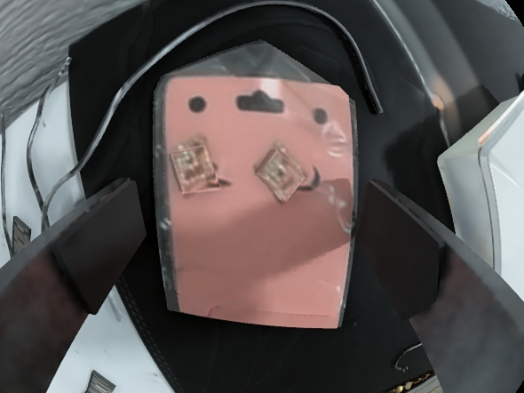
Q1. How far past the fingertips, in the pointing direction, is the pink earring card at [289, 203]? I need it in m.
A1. 0.007

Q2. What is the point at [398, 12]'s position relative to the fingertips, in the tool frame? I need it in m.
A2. right: 0.085, up: 0.101, forward: 0.050

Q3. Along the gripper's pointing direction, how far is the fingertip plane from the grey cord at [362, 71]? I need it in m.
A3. 0.029

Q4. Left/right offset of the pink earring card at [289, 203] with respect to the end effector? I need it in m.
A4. right: 0.014

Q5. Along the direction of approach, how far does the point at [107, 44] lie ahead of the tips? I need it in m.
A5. 0.040

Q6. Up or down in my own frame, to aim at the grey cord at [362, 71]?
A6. up

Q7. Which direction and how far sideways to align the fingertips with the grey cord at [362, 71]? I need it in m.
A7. right: 0.049

